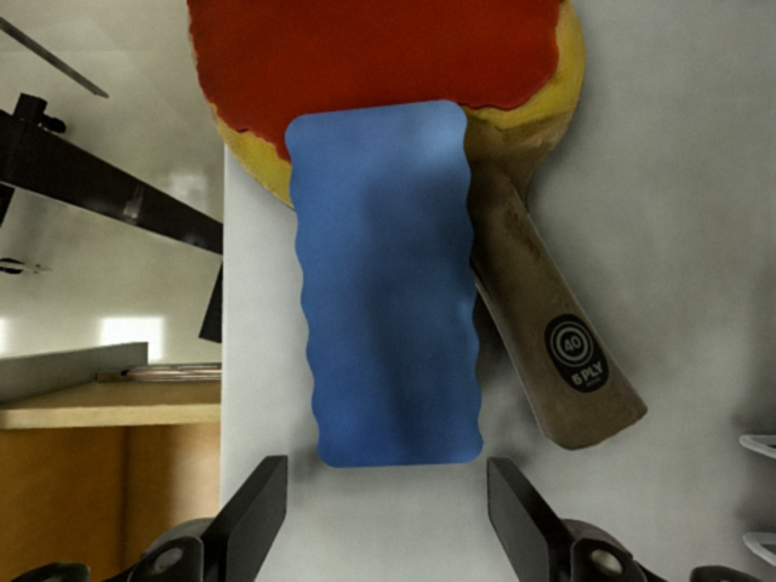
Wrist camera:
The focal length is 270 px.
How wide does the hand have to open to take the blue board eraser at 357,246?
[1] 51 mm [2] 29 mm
1

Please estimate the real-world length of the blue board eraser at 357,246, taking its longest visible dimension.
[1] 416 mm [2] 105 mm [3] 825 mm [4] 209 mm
2

